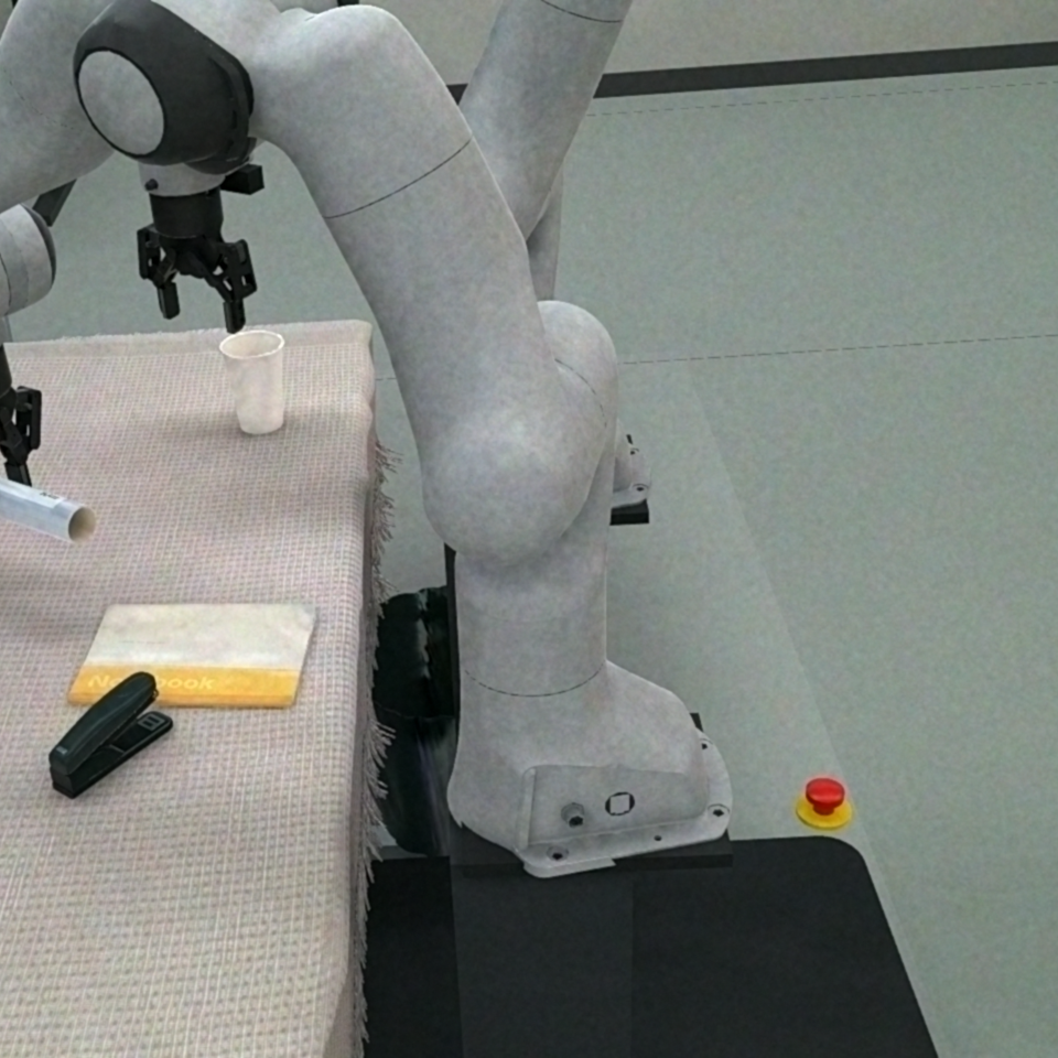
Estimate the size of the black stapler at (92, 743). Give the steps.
True size ~ 11.1 cm
Opposite edges: (50, 774), (157, 697)
Apparent size = sqrt((157 - 50)**2 + (774 - 697)**2) = 132 px
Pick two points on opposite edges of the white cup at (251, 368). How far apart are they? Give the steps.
True size ~ 12.0 cm
Opposite edges: (251, 330), (251, 433)
Apparent size = 433 - 330 = 103 px
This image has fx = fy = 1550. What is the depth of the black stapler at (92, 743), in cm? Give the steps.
Distance from the camera = focal length * true size / apparent size = 1550 * 11.1 / 132 = 130.3 cm
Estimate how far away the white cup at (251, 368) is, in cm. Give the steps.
Distance from the camera = focal length * true size / apparent size = 1550 * 12.0 / 103 = 180.6 cm
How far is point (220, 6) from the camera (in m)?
0.95
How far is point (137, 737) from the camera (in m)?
1.33
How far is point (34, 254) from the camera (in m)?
1.29
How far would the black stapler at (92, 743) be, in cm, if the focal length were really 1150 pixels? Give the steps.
Distance from the camera = focal length * true size / apparent size = 1150 * 11.1 / 132 = 96.7 cm
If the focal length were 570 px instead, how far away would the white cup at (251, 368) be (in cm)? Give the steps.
Distance from the camera = focal length * true size / apparent size = 570 * 12.0 / 103 = 66.4 cm
